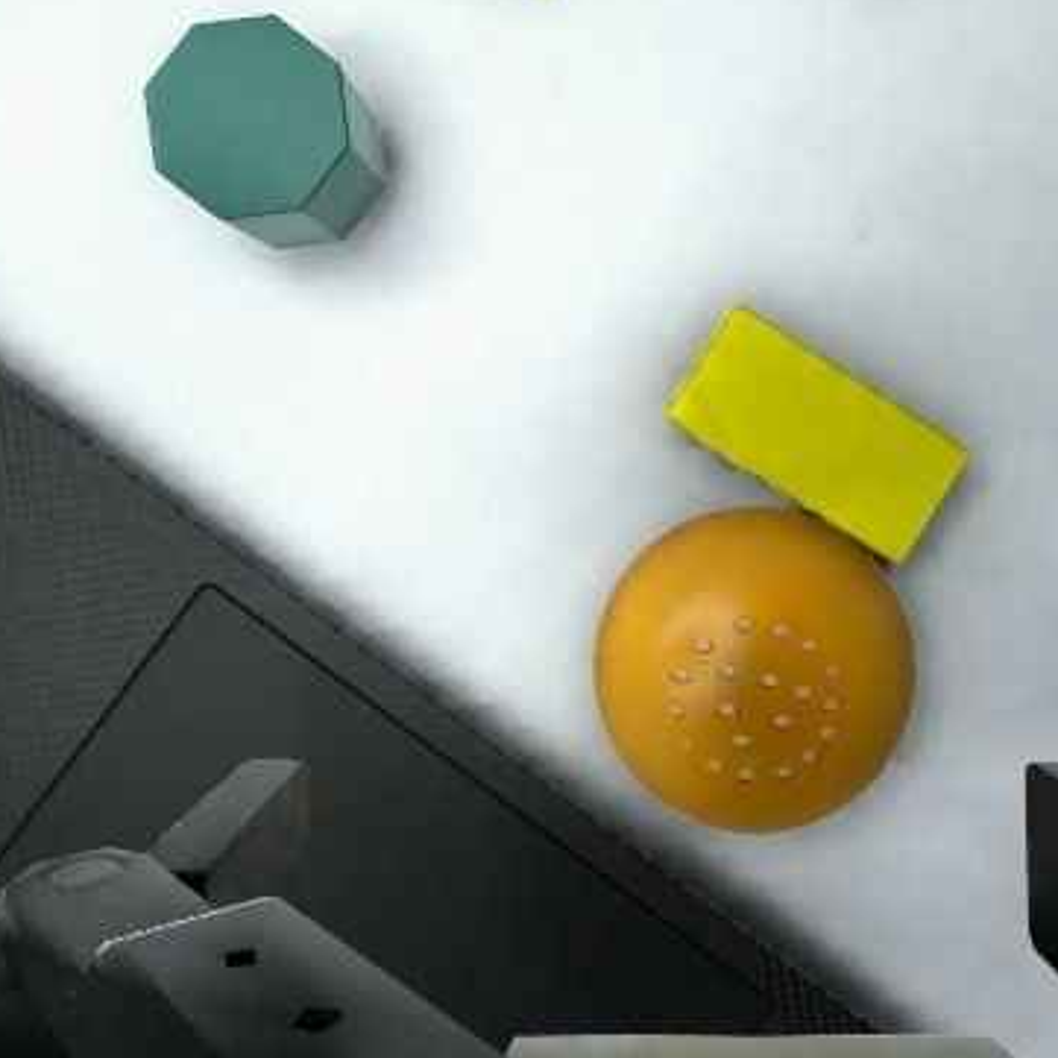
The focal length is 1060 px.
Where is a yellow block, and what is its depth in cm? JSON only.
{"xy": [810, 444], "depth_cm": 22.6}
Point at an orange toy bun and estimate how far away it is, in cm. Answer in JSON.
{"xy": [778, 631], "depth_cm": 22.1}
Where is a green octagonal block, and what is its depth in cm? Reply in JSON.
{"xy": [282, 180], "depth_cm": 20.0}
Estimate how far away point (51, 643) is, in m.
0.224
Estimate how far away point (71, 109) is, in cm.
23.9
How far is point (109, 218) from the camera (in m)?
0.239
